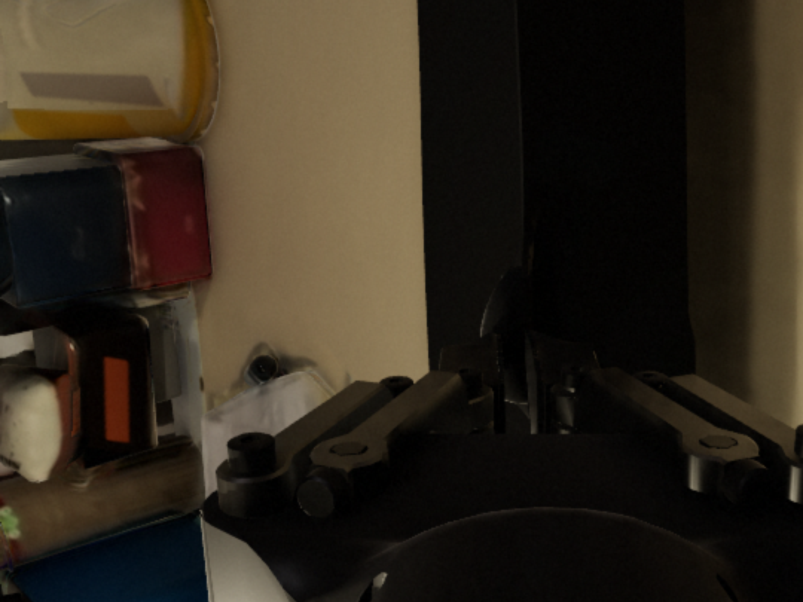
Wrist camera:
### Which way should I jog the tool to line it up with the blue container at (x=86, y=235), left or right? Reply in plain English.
It's left for the blue container at (x=86, y=235).

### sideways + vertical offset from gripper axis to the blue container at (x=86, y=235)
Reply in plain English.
Go 25.0 cm to the left and 3.7 cm down.

